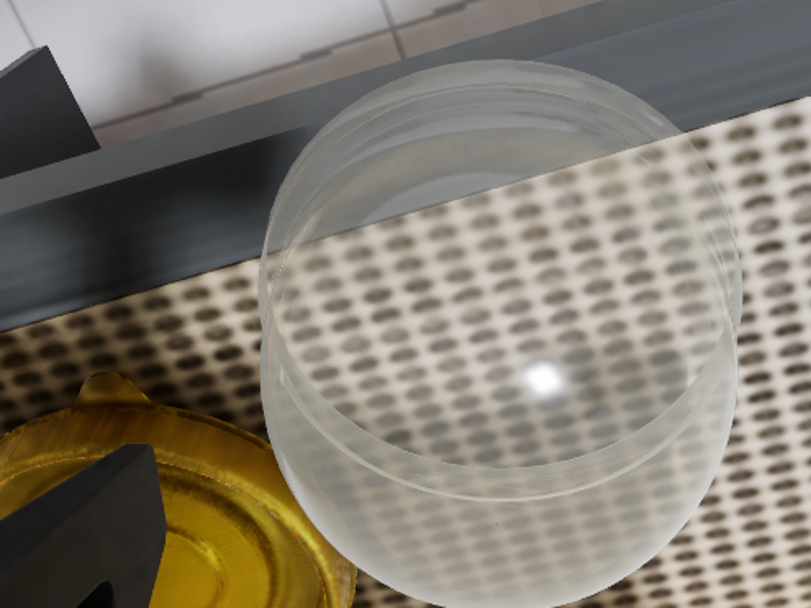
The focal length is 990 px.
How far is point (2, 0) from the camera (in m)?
0.839
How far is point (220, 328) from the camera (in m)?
0.153
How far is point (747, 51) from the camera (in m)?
0.135
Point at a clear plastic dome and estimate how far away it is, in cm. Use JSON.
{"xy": [454, 267], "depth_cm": 10.3}
